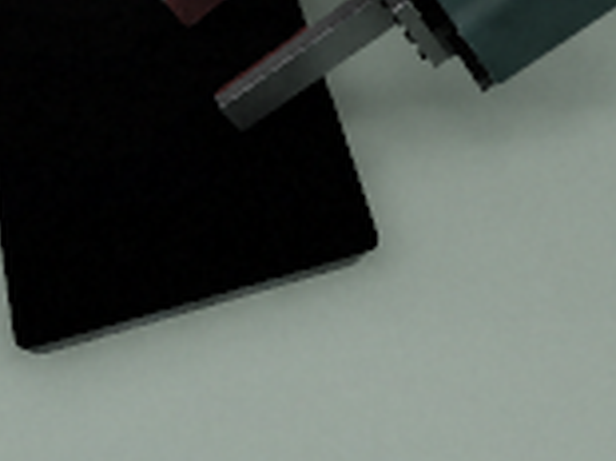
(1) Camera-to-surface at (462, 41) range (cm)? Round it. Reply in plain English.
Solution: Roughly 58 cm from the viewpoint.
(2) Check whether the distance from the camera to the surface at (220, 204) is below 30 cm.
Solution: no
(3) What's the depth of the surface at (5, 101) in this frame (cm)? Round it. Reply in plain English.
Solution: I'd estimate 63 cm.
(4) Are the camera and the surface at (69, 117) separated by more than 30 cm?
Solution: yes
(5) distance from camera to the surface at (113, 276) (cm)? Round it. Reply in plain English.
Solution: About 58 cm from the camera.
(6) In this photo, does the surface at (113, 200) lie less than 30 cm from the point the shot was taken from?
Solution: no
